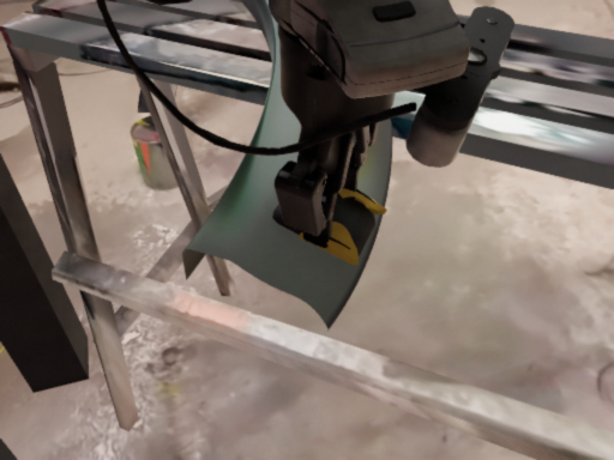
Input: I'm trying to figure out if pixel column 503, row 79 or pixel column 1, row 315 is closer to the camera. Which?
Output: pixel column 503, row 79
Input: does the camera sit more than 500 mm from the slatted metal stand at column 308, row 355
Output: yep
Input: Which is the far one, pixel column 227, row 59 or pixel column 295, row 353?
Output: pixel column 295, row 353
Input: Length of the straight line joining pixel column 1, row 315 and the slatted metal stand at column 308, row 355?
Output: 763 mm
